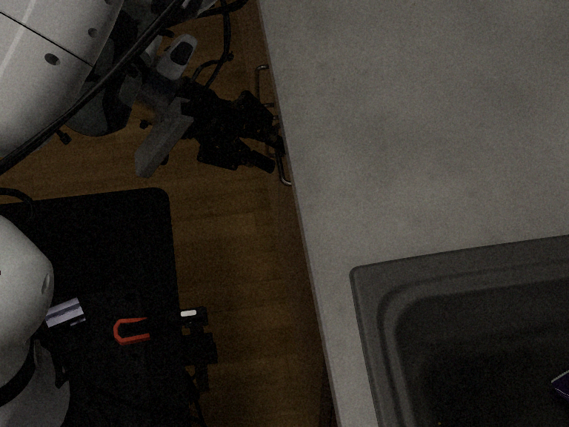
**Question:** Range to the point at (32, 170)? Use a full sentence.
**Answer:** The distance between the lens and the point at (32, 170) is 2.36 meters.

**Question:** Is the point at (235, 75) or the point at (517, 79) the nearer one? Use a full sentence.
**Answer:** Of the point at (235, 75) and the point at (517, 79), the one in front from the camera's view is the point at (517, 79).

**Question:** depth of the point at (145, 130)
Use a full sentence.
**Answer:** The range from the camera to the point at (145, 130) is 2.42 meters.

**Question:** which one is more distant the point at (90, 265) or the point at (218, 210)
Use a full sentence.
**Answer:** Seen from the camera, of the point at (90, 265) and the point at (218, 210) the further one is the point at (218, 210).

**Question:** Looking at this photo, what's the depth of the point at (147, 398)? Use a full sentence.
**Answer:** The estimated depth of the point at (147, 398) from the camera is 1.18 meters.

